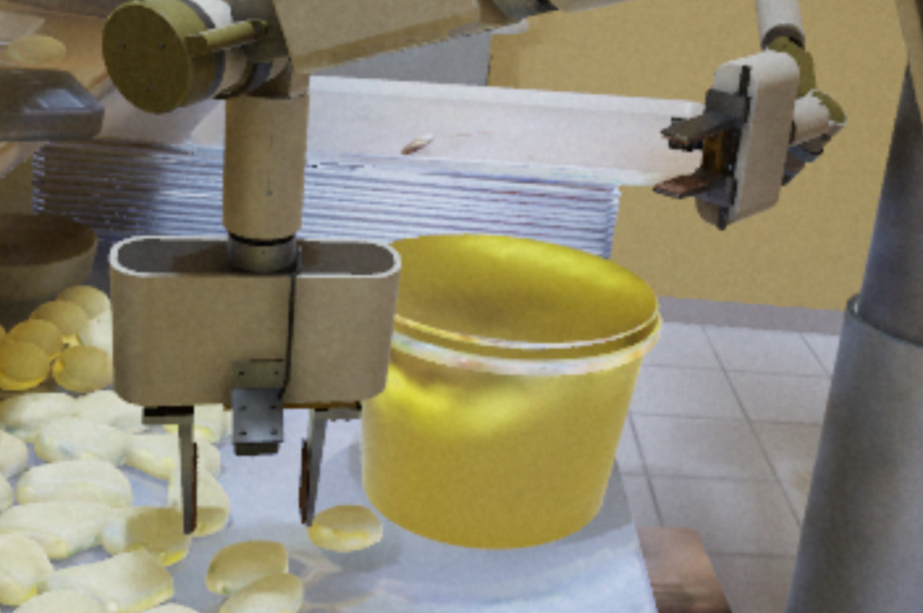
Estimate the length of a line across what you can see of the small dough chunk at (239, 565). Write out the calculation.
Real size ≈ 4.9 cm
Opposite edges: (205, 579), (285, 548)
Size in pixels = √((285 − 205)² + (579 − 548)²) = 86 px
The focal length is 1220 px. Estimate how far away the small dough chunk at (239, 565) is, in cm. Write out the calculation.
Depth = focal length × real size / size in pixels = 1220 × 4.9 / 86 = 69.5 cm
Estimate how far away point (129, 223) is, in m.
1.254
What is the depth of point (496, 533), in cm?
81.0
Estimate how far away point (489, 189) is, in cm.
129.1
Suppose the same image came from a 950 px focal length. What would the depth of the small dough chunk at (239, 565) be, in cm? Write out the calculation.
Depth = focal length × real size / size in pixels = 950 × 4.9 / 86 = 54.1 cm
